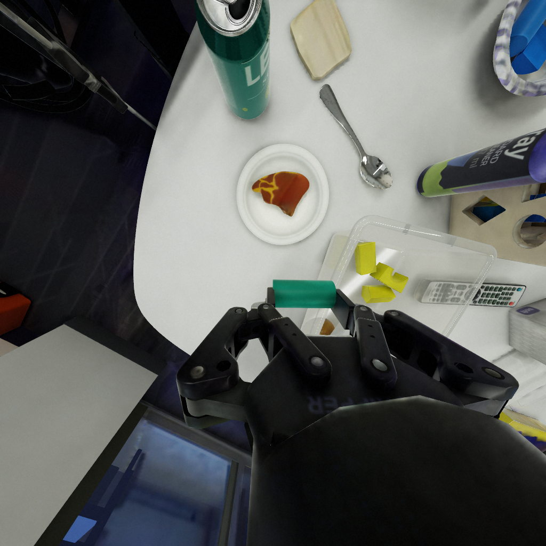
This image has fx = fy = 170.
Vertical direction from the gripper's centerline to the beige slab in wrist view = Up.
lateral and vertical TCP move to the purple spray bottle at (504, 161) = Right by 0.22 m and up by 0.13 m.
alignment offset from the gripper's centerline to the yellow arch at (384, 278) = Right by 0.18 m and down by 0.03 m.
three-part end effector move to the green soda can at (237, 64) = Left by 0.06 m, up by 0.21 m and forward by 0.06 m.
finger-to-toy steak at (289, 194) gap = 0.18 m.
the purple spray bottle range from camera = 0.18 m.
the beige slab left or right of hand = Right.
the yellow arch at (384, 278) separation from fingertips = 0.22 m.
